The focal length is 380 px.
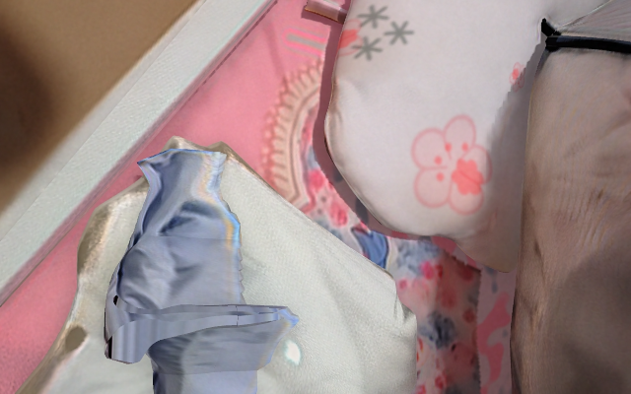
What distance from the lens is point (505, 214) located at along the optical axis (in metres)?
0.295

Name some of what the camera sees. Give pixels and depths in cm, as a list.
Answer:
- light blue cloth (171, 274): 19.3 cm

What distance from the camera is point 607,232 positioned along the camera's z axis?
0.619ft

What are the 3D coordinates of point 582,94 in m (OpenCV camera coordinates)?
(0.165, -0.064, 0.239)

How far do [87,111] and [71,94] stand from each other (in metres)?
0.014

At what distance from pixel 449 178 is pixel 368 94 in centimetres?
8.4

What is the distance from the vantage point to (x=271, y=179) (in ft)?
0.929

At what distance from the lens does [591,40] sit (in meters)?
0.238

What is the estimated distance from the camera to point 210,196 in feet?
0.749

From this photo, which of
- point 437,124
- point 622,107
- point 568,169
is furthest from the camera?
point 437,124

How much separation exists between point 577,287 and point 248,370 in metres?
0.186

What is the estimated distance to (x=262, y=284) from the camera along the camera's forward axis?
0.779 feet

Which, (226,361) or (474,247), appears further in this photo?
(474,247)

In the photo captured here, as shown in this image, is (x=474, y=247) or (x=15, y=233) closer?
(x=15, y=233)

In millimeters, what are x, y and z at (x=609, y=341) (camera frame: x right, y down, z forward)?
(138, 68, 180)

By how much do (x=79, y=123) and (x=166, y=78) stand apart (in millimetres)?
60

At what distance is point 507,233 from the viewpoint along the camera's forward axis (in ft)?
0.982

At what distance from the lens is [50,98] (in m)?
0.234
